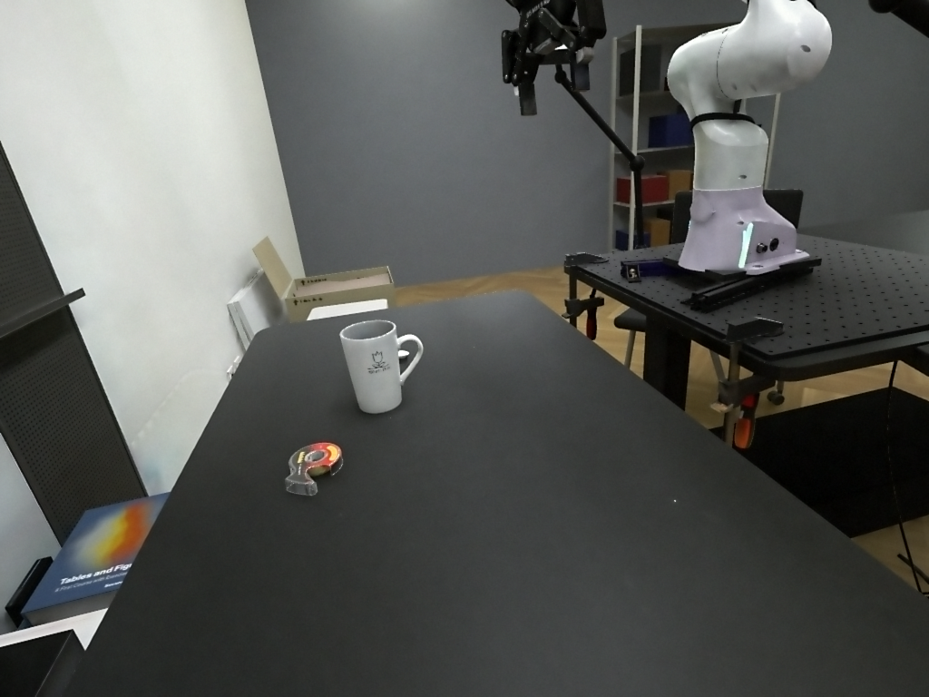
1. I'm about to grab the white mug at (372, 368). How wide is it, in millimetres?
117 mm.
